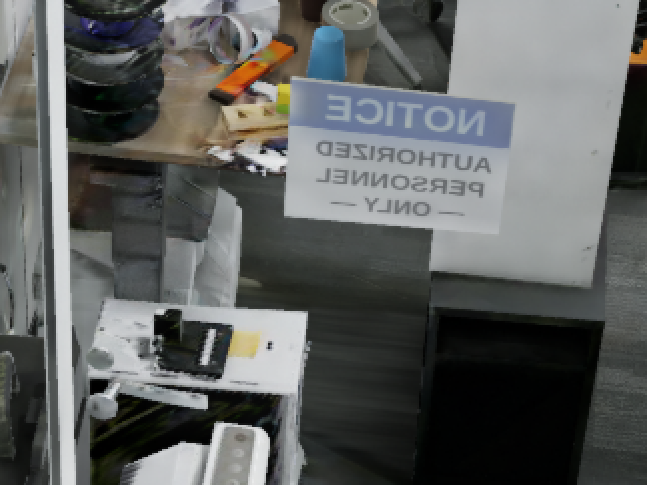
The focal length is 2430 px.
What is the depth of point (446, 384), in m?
4.513
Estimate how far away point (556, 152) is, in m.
4.210
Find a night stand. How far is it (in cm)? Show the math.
Location: (470, 424)
Edges: (425, 337), (598, 353)
Span in pixels = sqrt((598 - 425)^2 + (353 - 337)^2) = 174 px
True span ≈ 31.3 cm
Depth = focal length * true span / span in pixels = 2430 * 31.3 / 174 = 437.1 cm
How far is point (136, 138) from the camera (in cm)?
431.6
